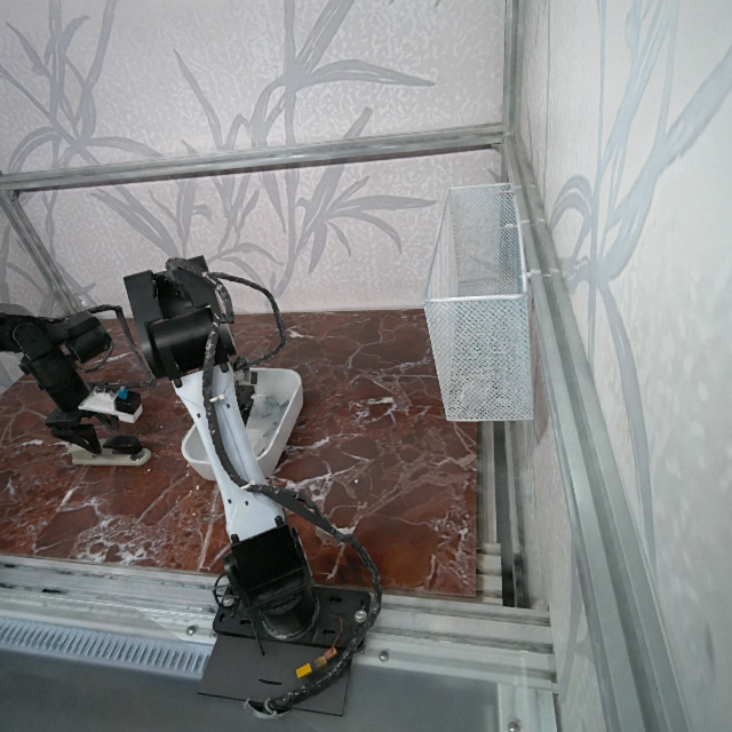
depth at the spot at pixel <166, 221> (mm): 1211
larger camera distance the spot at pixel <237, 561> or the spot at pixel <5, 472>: spot at pixel <5, 472>
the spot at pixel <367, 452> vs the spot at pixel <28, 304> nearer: spot at pixel <367, 452>
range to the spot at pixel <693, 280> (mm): 203
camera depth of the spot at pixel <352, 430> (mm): 895
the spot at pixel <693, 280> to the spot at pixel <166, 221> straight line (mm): 1230
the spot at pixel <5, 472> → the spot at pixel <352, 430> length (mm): 672
